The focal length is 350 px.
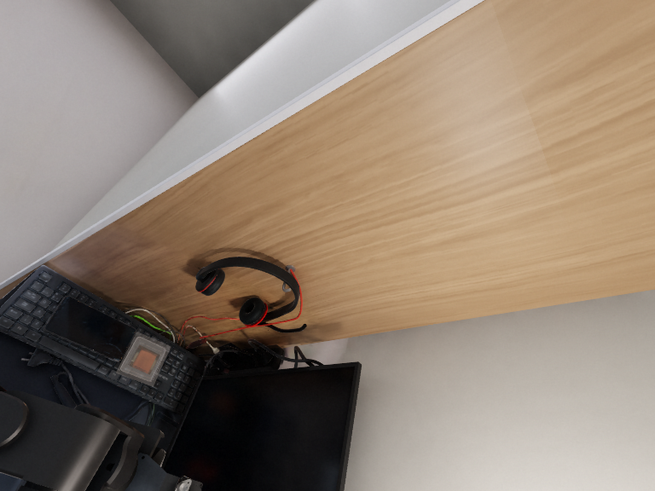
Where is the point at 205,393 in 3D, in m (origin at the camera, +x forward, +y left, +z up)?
(0.767, 0.263, -0.320)

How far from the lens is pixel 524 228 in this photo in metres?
0.445

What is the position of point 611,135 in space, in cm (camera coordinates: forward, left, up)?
(34.2, -27.5, 10.7)

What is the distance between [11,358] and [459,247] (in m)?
0.793

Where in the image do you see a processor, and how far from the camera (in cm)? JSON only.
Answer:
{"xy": [143, 349], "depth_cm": 77.4}

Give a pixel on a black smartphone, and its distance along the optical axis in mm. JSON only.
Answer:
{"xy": [90, 326], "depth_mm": 713}

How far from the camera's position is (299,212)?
0.507m

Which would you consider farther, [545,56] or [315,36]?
[315,36]

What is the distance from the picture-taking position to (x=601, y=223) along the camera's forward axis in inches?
16.44

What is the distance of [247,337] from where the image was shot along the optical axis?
0.852 meters

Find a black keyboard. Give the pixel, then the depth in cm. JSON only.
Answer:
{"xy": [38, 298], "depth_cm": 67.1}

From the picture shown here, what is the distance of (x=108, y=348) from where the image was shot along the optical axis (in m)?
0.727

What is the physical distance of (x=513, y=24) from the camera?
0.294 metres

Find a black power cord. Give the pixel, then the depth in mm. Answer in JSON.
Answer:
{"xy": [39, 356], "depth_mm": 655}

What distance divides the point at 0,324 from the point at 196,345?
354mm

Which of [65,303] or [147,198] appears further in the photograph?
[65,303]

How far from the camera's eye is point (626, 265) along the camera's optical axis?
0.456 metres

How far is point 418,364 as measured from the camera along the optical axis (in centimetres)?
61.4

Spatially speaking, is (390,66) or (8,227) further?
(8,227)

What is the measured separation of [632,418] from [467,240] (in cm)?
27.1

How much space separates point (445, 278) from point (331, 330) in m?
0.291
